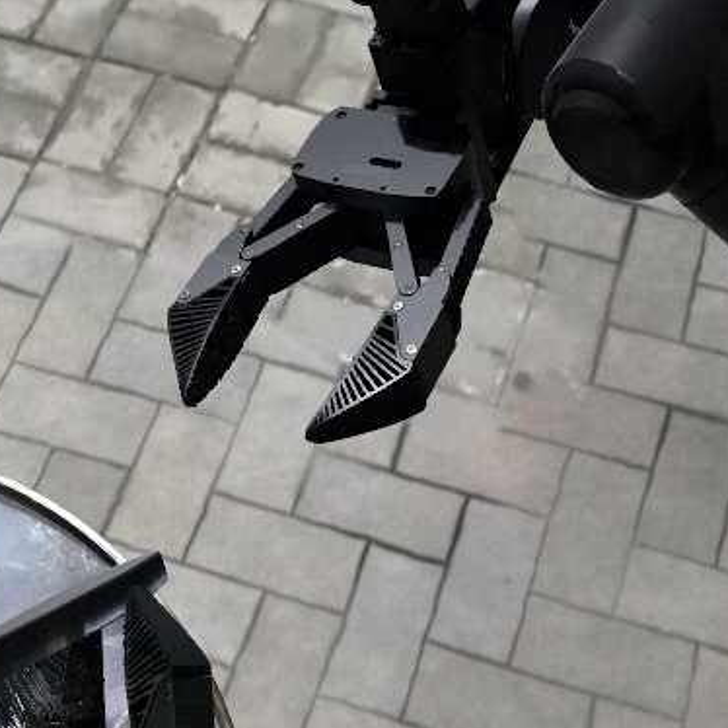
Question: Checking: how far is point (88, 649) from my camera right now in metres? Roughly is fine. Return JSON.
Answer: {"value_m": 0.67}

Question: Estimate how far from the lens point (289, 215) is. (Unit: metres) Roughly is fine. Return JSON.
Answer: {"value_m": 0.72}

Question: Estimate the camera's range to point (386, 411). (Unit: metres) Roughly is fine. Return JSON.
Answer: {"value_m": 0.63}

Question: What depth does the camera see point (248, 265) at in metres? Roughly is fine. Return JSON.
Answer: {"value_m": 0.68}

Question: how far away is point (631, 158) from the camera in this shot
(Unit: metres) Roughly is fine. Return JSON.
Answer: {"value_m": 0.69}

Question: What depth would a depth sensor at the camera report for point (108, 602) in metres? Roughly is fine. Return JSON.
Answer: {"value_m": 0.64}

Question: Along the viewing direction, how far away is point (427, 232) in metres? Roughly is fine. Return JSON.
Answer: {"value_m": 0.70}

